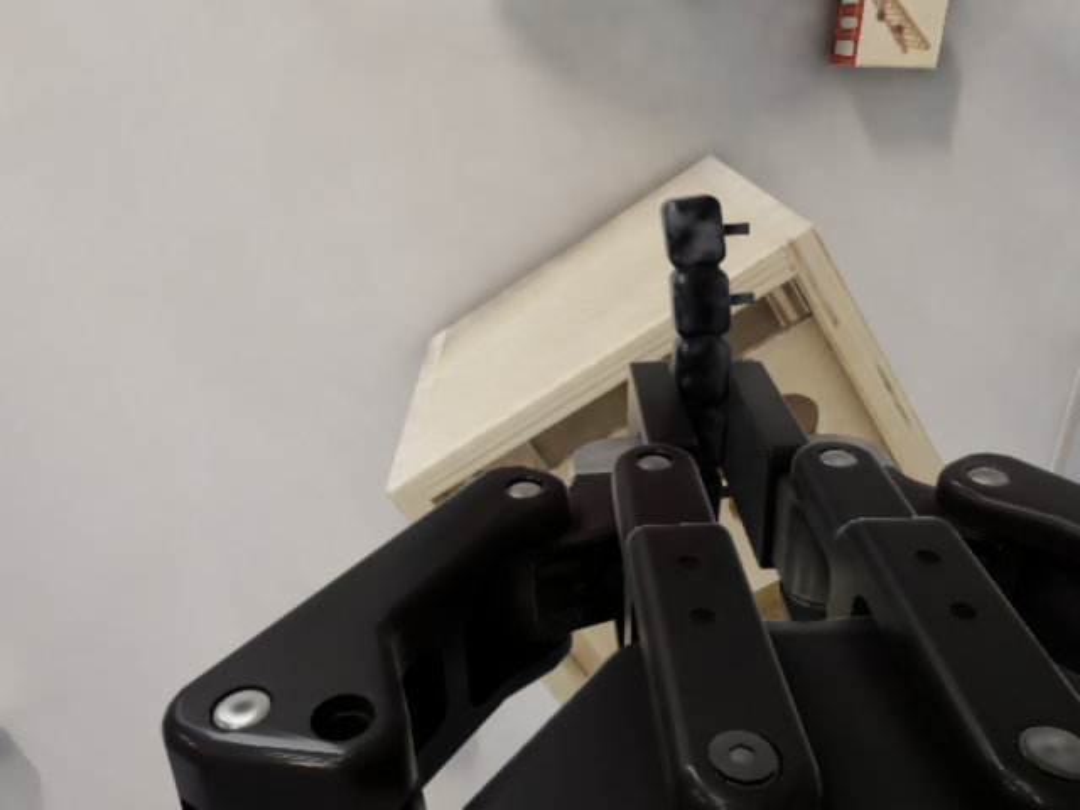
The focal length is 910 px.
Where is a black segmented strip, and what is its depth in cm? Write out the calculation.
Location: (701, 375)
Endpoints: (702, 194), (725, 497)
Span in pixels = sqrt((725 - 702)^2 + (497 - 194)^2) = 304 px
Actual span ≈ 5.8 cm
Depth = focal length * actual span / span in pixels = 910 * 5.8 / 304 = 17.4 cm
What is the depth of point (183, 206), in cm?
37.1
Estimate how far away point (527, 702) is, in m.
0.473
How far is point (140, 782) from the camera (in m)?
0.488
